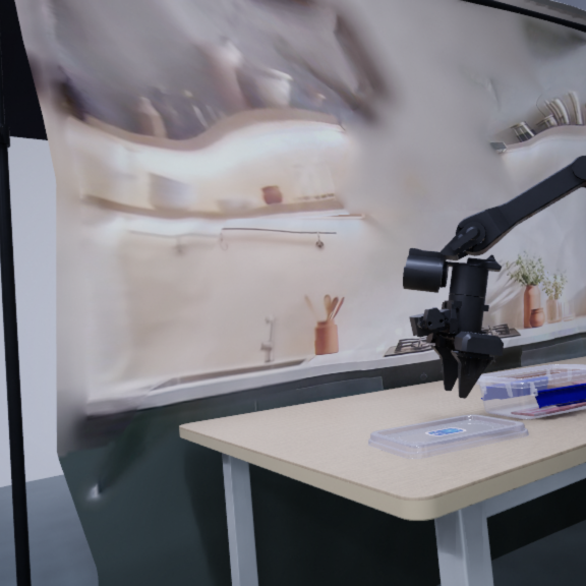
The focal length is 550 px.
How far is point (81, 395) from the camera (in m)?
1.165
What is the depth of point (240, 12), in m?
1.482
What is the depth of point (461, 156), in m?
1.724
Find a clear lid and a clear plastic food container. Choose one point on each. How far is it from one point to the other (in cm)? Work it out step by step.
Clear lid: at (424, 445), depth ≈ 72.8 cm
Clear plastic food container: at (519, 395), depth ≈ 91.3 cm
Difference in the image plane ≈ 19.1 cm
Depth difference = 91.3 - 72.8 = 18.5 cm
Total distance = sqrt(difference in the image plane^2 + depth difference^2) = sqrt(19.1^2 + 18.5^2) = 26.6 cm
